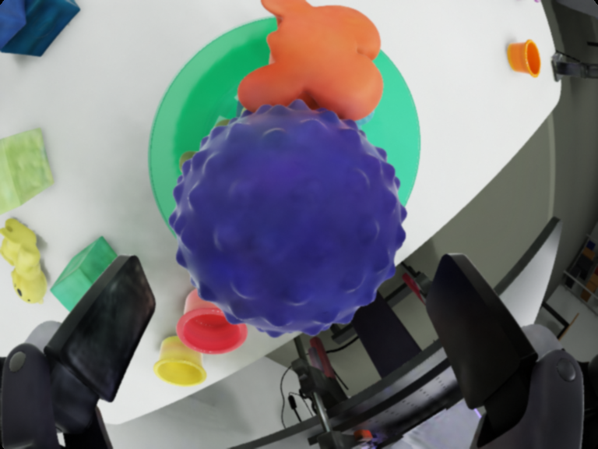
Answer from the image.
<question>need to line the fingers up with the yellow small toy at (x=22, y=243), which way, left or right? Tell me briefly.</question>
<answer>Left!</answer>
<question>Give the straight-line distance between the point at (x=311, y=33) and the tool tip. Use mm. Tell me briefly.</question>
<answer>Close to 82 mm.</answer>
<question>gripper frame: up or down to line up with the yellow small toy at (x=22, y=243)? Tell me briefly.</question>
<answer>Move the gripper down.</answer>
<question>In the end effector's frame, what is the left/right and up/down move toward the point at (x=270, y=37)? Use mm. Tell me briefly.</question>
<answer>Go 8 mm to the left and 71 mm up.</answer>
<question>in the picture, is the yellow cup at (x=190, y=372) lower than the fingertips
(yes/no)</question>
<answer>Yes.</answer>
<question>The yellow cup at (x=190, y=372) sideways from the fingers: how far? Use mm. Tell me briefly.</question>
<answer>Maybe 134 mm to the left.</answer>
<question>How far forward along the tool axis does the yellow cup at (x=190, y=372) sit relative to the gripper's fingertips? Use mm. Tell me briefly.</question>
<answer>Estimated 80 mm.</answer>
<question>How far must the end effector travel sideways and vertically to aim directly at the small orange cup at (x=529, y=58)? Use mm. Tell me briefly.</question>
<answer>Shift it 315 mm to the right and 153 mm up.</answer>
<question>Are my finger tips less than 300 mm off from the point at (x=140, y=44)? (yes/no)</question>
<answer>yes</answer>
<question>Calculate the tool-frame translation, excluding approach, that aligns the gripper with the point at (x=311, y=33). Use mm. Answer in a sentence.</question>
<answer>The gripper should go 8 mm to the right and 72 mm up.</answer>
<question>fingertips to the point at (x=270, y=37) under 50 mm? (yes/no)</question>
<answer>no</answer>
